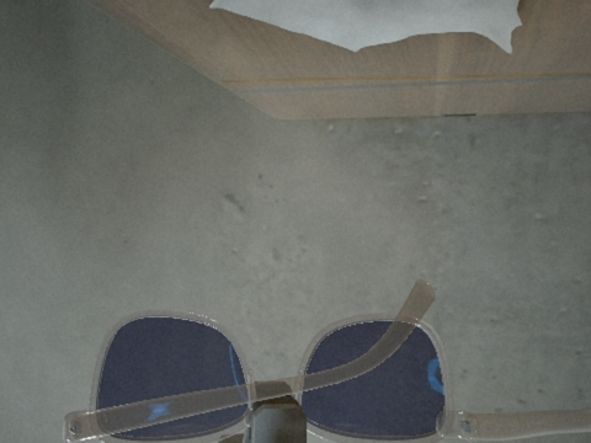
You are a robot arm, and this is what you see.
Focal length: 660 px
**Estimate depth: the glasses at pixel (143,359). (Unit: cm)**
Approx. 23.2 cm.

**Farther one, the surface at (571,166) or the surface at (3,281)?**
The surface at (3,281).

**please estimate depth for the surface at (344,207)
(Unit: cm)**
Approx. 90.7 cm.

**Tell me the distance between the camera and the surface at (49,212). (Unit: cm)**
Approx. 99.6 cm.

